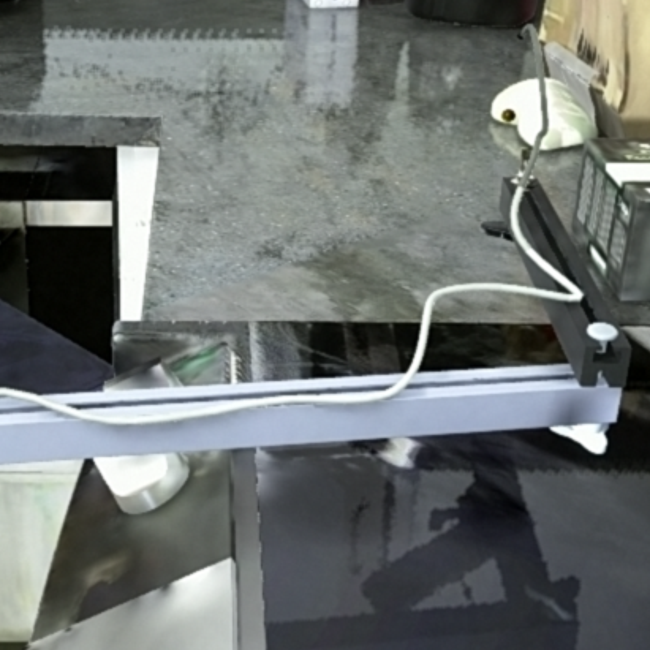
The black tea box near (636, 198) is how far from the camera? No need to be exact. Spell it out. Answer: three feet
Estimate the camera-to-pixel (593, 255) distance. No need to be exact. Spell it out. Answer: three feet
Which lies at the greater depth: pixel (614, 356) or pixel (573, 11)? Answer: pixel (573, 11)
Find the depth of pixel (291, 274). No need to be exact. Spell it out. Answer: three feet
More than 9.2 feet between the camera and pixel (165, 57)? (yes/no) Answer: no
